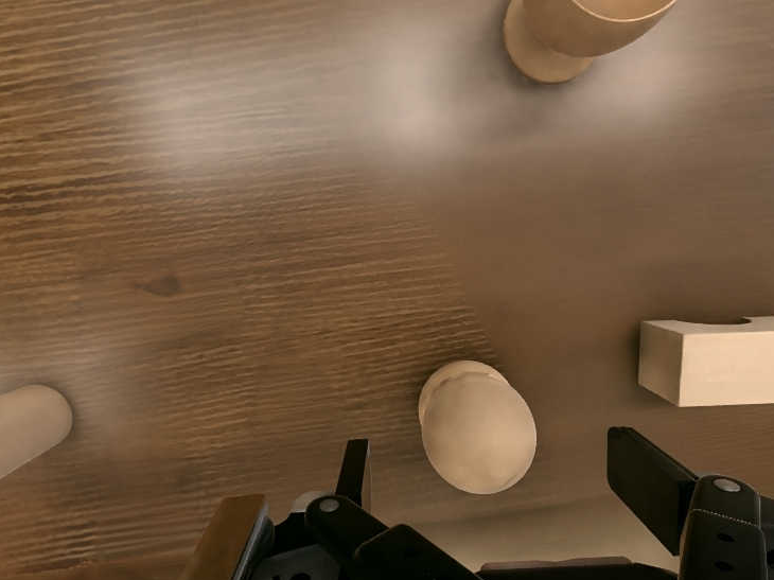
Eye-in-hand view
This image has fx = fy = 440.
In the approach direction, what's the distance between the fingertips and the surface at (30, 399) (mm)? 25 mm.
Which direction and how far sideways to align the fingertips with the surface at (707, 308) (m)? Right: 0.109 m.
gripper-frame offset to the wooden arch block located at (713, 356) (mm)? Right: 91 mm, then up: 30 mm, then forward: 10 mm.
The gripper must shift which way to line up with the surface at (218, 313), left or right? Left.
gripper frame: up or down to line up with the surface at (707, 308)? Up.
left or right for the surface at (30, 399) Left.
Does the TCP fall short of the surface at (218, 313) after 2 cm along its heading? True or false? True.
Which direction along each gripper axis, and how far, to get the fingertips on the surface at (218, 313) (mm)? Left: 109 mm, then up: 43 mm, then forward: 39 mm.
